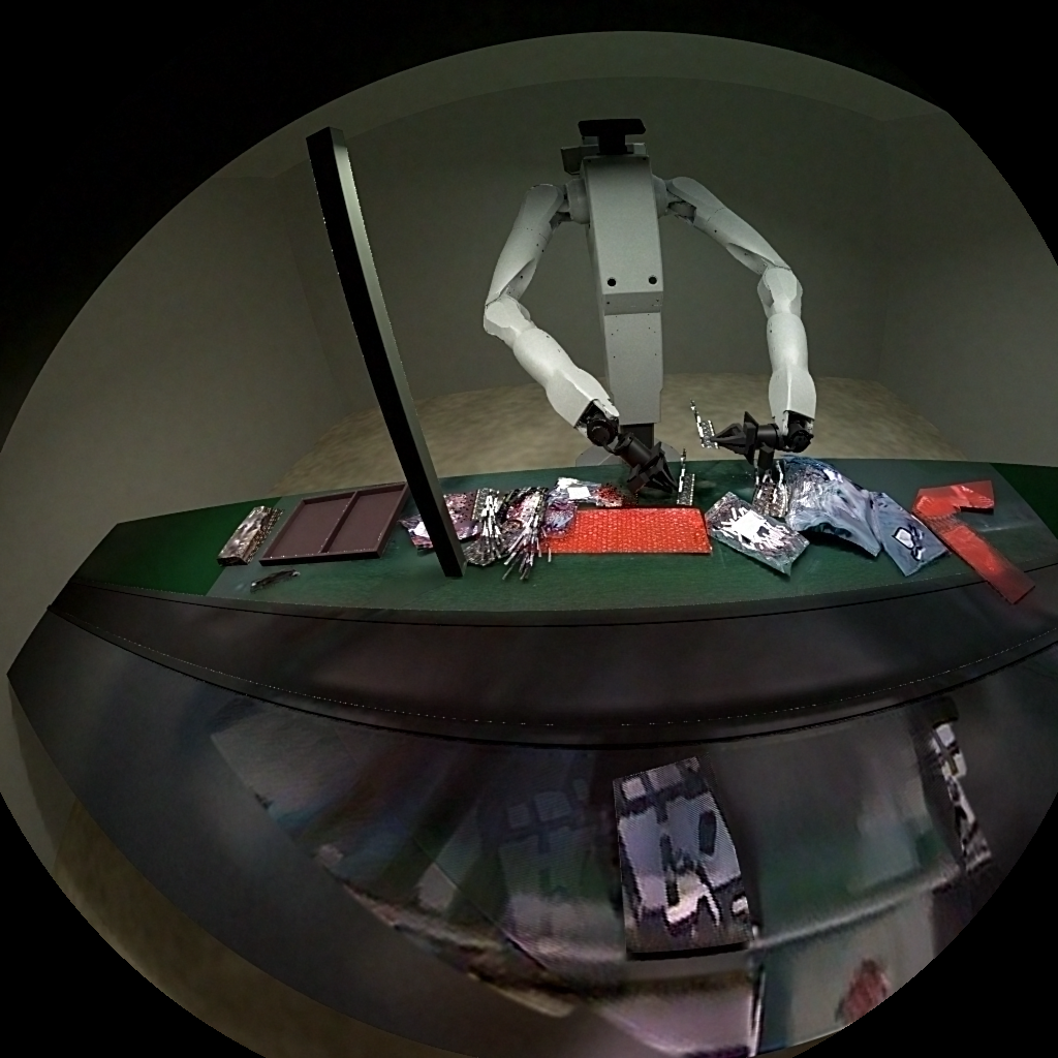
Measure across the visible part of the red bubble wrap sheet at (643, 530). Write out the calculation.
Actual size: about 29.7 cm
Endpoints: (567, 530), (705, 530)
Size in the image = 705 - 567 = 138 px
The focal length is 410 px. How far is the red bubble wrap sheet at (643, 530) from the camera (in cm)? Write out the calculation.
Distance = focal length * actual size / size in the image = 410 * 29.7 / 138 = 88.2 cm
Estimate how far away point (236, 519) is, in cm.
122.1
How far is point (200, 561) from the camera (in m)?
1.052
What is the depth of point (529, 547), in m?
0.857
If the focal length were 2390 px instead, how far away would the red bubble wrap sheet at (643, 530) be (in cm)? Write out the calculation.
Distance = focal length * actual size / size in the image = 2390 * 29.7 / 138 = 514.4 cm
